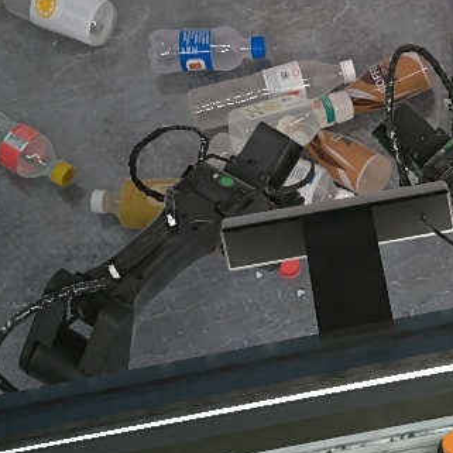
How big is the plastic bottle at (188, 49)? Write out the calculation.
Actual size ≈ 13.8 cm
Edge pixels: (148, 51), (251, 48)
Apparent size = sqrt((251 - 148)^2 + (51 - 48)^2) = 103 px
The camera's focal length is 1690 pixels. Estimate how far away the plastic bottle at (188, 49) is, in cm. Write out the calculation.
Distance = focal length * actual size / apparent size = 1690 * 13.8 / 103 = 226.4 cm
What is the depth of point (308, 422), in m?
1.14
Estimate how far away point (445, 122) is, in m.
2.11
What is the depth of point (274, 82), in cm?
224.1
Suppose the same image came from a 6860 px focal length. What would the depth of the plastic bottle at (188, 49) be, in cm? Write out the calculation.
Distance = focal length * actual size / apparent size = 6860 * 13.8 / 103 = 919.1 cm
